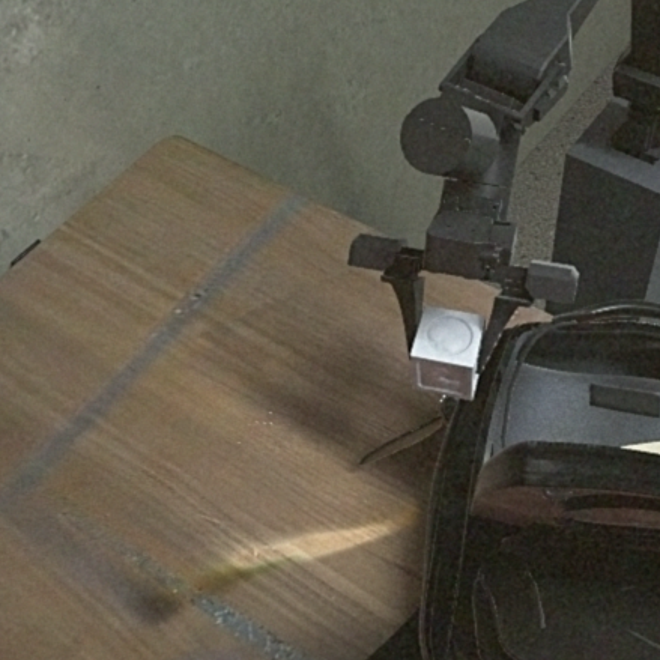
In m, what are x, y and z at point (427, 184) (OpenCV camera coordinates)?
(0.197, -0.294, 2.076)

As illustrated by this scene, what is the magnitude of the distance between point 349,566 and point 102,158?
607 millimetres

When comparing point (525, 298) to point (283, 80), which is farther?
point (283, 80)

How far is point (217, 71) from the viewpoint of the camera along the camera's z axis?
1.368 meters

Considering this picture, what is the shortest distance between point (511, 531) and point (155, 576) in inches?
13.62

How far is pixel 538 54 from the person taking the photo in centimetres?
79.2

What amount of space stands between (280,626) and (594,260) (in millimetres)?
687

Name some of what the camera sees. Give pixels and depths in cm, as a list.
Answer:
- small white block [444,363]: 84.2 cm

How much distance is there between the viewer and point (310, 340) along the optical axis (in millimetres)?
1112

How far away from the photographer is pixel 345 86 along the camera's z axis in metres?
1.646

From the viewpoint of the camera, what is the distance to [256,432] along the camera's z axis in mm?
1048

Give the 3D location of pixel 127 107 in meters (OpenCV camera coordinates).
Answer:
(-0.246, -0.270, 1.261)

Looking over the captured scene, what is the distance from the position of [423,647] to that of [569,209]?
710 millimetres

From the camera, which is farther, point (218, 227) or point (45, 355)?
point (218, 227)

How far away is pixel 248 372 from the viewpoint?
3.588 ft

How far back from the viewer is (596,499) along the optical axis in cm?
63.5

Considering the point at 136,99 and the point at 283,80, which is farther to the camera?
the point at 283,80

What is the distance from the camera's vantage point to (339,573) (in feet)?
3.112
